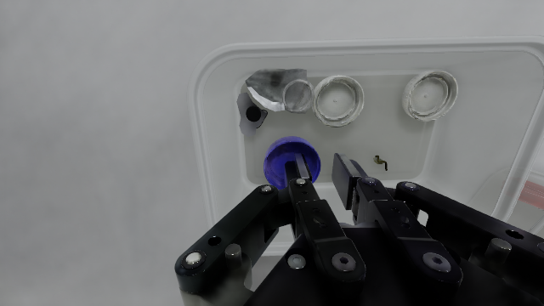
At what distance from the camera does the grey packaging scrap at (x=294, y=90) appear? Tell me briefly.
Close to 0.141 metres.
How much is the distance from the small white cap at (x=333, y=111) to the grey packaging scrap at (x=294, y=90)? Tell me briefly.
Roughly 0.034 metres in a straight line.
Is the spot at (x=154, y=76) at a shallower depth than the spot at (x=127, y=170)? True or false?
True
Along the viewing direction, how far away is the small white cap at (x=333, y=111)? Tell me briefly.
Estimated at 0.158 metres.
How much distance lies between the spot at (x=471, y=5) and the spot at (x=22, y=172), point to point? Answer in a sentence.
I'd say 0.322 metres.
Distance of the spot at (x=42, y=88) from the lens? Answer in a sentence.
Its depth is about 0.151 metres.
